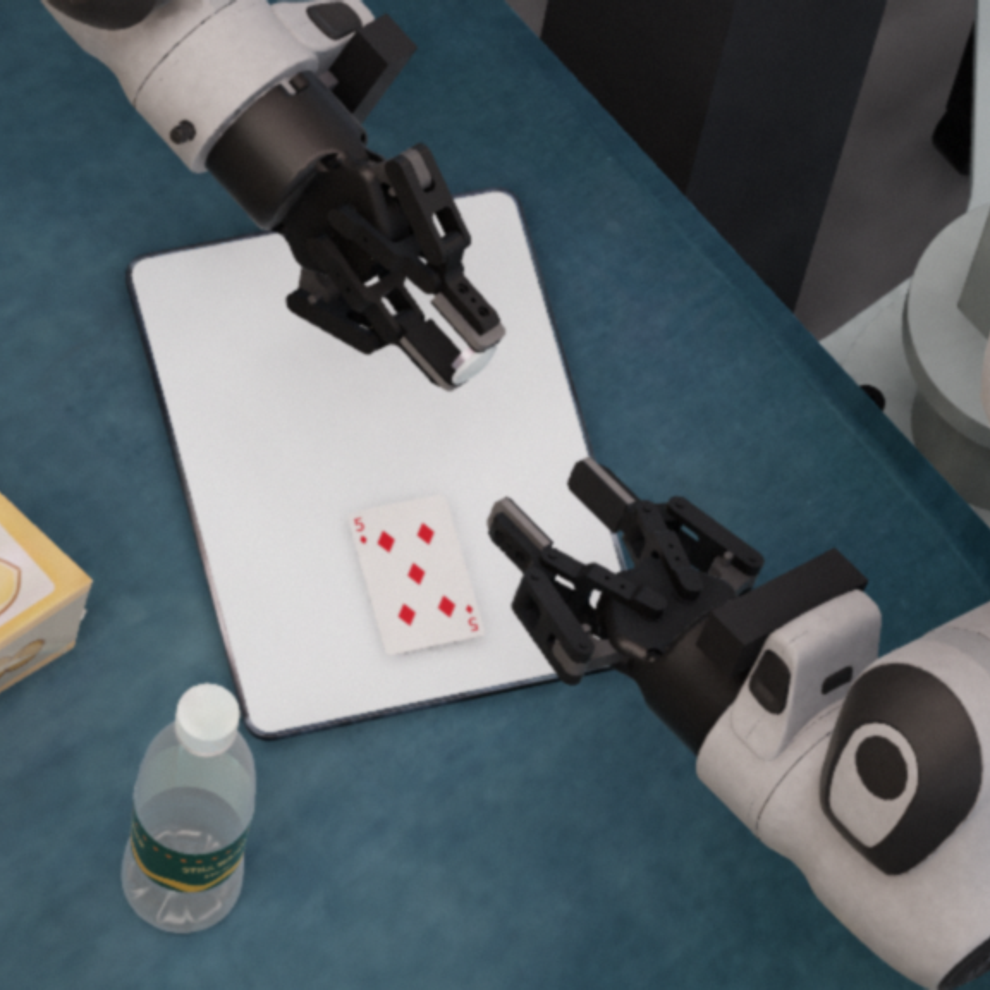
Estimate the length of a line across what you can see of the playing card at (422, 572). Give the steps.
Real size ≈ 5.4 cm
Edge pixels: (367, 588), (463, 561)
Size in pixels = √((463 - 367)² + (588 - 561)²) = 100 px
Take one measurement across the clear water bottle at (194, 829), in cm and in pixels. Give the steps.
Real size ≈ 5.9 cm
Edge pixels: (132, 819), (247, 838)
Size in pixels = √((247 - 132)² + (838 - 819)²) = 117 px
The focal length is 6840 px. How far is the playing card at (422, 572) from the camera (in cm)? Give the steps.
Depth = focal length · real size / size in pixels = 6840 · 5.4 / 100 = 369.4 cm
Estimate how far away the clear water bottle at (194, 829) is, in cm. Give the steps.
Depth = focal length · real size / size in pixels = 6840 · 5.9 / 117 = 344.9 cm
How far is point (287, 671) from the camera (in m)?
3.628
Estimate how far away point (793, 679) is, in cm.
334.6
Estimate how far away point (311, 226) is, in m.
3.542
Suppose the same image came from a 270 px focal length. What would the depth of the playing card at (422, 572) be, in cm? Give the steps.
Depth = focal length · real size / size in pixels = 270 · 5.4 / 100 = 14.6 cm
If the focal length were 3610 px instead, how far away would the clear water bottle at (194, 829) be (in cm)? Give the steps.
Depth = focal length · real size / size in pixels = 3610 · 5.9 / 117 = 182.0 cm
